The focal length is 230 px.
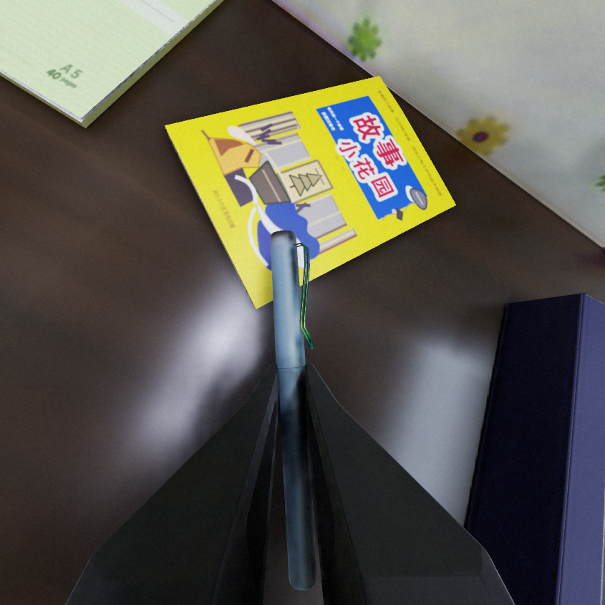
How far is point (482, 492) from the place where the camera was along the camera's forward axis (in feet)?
0.605

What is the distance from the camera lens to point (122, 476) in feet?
0.432

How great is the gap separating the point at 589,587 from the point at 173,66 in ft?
1.389

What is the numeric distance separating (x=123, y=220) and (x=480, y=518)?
318 mm

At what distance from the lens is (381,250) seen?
0.197 meters

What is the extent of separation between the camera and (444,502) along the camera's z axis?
0.606ft

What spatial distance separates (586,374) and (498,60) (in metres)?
0.240

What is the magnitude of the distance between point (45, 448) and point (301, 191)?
0.711 feet

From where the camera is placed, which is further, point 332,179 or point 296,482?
point 332,179

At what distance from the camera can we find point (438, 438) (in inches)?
7.47

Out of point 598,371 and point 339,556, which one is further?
point 598,371

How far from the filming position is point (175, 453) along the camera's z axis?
0.140m

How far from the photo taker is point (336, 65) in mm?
209

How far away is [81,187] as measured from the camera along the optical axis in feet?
0.455

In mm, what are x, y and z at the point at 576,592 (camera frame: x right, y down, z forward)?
(140, 147, 139)

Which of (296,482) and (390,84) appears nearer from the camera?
(296,482)

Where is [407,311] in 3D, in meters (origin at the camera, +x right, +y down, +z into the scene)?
(0.084, 0.004, 0.196)

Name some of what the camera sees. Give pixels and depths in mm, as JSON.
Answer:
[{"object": "pen", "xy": [303, 491], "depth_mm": 95}, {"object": "yellow paperback book", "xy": [374, 179], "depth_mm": 188}]
